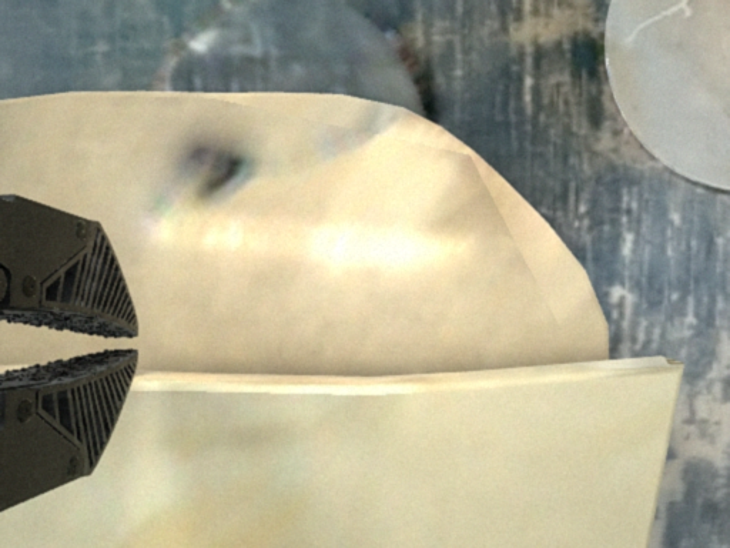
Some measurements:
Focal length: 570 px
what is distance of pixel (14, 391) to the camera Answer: 4.7 in
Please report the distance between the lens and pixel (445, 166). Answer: 8.8 in
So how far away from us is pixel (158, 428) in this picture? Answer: 8.1 in
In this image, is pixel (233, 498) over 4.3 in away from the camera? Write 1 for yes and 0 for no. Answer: 1
